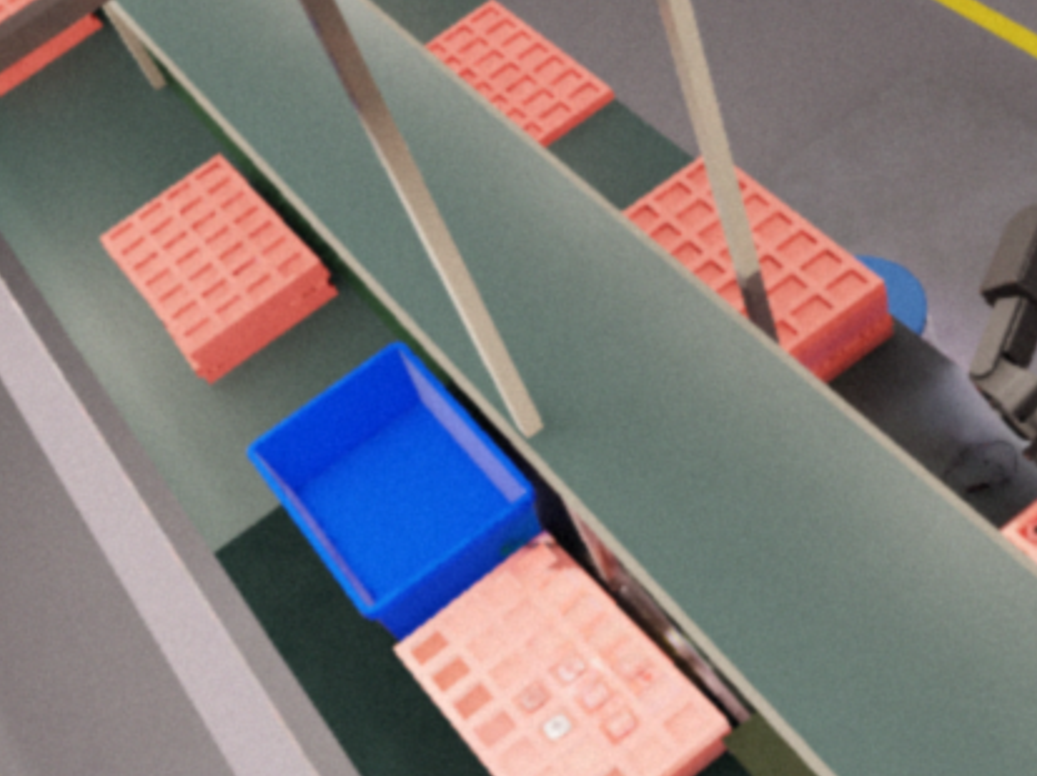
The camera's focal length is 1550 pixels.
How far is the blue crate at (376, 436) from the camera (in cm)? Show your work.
Real size ≈ 35.9 cm
Opposite edges: (316, 550), (480, 427)
Apparent size = √((480 − 316)² + (550 − 427)²) = 205 px
Distance from the camera = focal length × real size / apparent size = 1550 × 35.9 / 205 = 271.4 cm
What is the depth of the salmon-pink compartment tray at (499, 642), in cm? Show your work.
Real size ≈ 32.8 cm
Opposite edges: (478, 755), (638, 628)
Apparent size = √((638 − 478)² + (755 − 628)²) = 204 px
Distance from the camera = focal length × real size / apparent size = 1550 × 32.8 / 204 = 249.2 cm
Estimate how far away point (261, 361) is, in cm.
320.6
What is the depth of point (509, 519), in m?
2.613
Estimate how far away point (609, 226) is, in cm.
246.9
